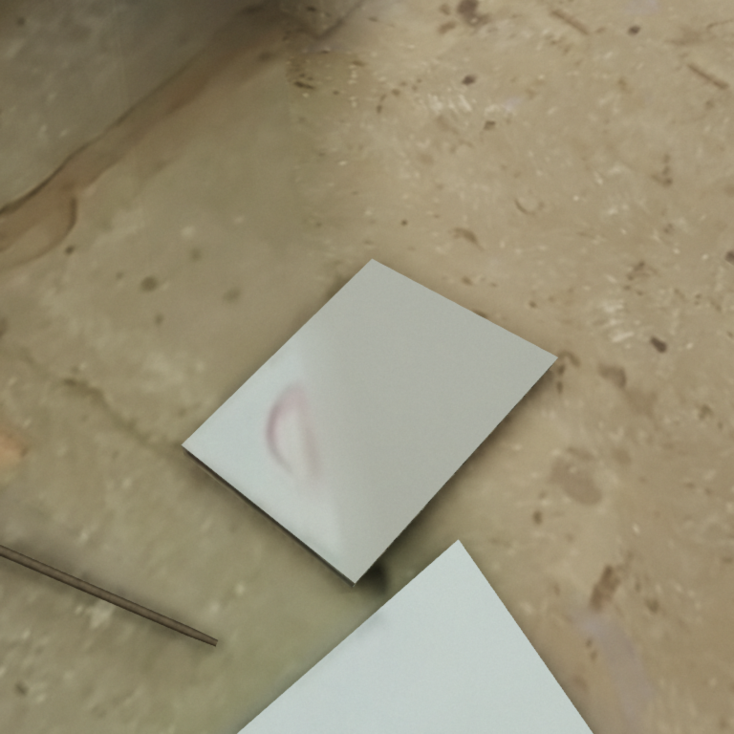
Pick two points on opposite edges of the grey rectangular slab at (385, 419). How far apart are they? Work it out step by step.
Real size ≈ 12.8 cm
Opposite edges: (292, 335), (451, 478)
Apparent size = sqrt((451 - 292)^2 + (478 - 335)^2) = 214 px
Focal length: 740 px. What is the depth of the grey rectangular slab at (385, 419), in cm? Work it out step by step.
Distance = focal length * real size / apparent size = 740 * 12.8 / 214 = 44.3 cm
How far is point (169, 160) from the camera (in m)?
0.524
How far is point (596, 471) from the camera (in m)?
0.460
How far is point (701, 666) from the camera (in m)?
0.415
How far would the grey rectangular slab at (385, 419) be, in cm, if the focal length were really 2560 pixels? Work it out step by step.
Distance = focal length * real size / apparent size = 2560 * 12.8 / 214 = 153.1 cm
